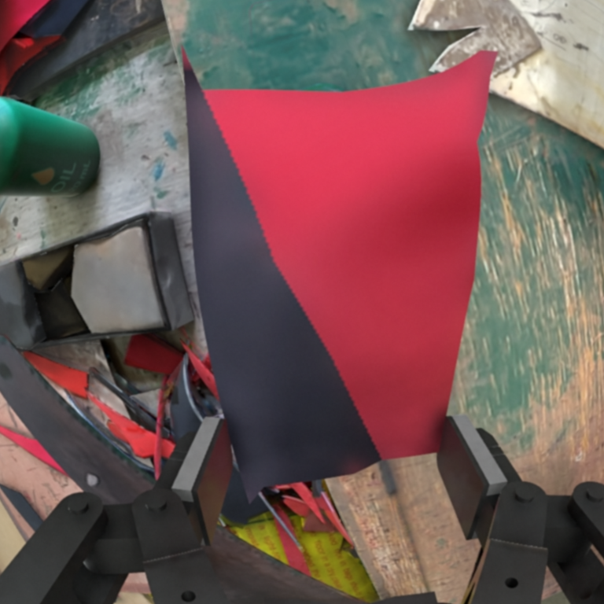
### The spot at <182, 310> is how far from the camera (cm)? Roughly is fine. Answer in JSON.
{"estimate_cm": 23}

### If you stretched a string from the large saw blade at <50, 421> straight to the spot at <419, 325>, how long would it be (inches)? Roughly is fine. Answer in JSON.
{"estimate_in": 6}

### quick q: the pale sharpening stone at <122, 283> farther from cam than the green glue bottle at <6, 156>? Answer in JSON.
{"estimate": true}

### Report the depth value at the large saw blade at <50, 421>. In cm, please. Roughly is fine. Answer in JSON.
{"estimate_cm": 15}

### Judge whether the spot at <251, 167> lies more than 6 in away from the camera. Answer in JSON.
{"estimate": false}

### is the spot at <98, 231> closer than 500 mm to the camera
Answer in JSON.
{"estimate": true}

